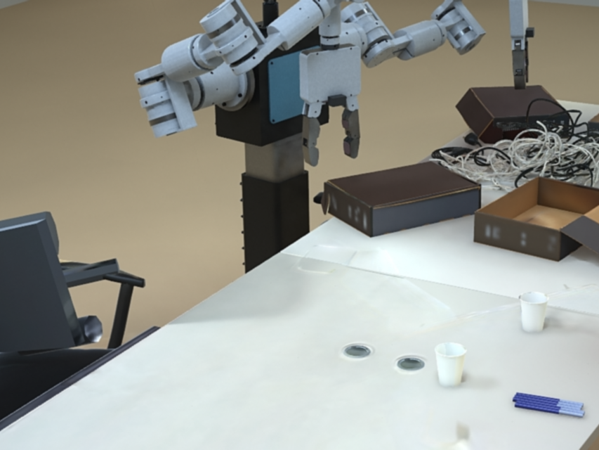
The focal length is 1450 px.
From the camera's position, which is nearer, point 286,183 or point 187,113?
point 187,113

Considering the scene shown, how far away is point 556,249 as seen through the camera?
345.1 cm

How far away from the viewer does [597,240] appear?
3.37 meters

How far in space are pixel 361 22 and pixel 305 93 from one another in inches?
26.70

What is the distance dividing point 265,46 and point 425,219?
2.207 ft

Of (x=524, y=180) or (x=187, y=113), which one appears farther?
(x=524, y=180)

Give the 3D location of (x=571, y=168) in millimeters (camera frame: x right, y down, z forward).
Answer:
(743, -154, 3947)

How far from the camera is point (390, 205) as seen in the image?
3634 mm

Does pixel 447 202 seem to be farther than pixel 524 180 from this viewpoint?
No

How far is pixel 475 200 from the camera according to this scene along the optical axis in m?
3.77

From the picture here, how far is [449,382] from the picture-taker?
2.85m

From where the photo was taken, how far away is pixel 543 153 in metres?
4.03

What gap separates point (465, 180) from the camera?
3.80 m

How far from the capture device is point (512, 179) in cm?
399.9

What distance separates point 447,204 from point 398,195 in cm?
13.4

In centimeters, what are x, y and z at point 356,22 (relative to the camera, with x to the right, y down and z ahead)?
(16.4, -58.1, 416.3)

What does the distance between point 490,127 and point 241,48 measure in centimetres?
126.6
